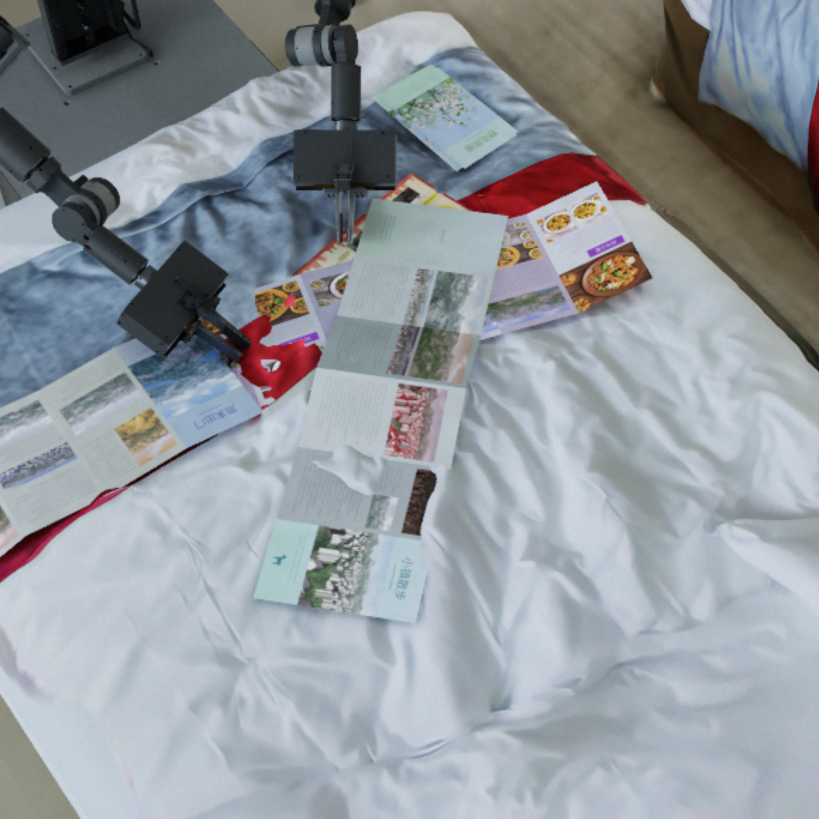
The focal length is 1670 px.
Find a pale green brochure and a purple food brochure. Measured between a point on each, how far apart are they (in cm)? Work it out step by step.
Pale green brochure: pixel (423, 320), depth: about 251.6 cm
Purple food brochure: pixel (577, 271), depth: about 257.8 cm
Gap across the image: about 24.6 cm
Depth gap = 257.8 - 251.6 = 6.2 cm
Distance = sqrt(gap across the image^2 + depth gap^2) = sqrt(24.6^2 + 6.2^2) = 25.4 cm
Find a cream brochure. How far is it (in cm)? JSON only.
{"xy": [415, 183], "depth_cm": 269.8}
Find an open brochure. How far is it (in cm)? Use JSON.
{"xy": [130, 406], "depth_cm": 240.8}
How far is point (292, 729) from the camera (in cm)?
212.1
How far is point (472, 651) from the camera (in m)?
2.191
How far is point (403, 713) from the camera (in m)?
2.142
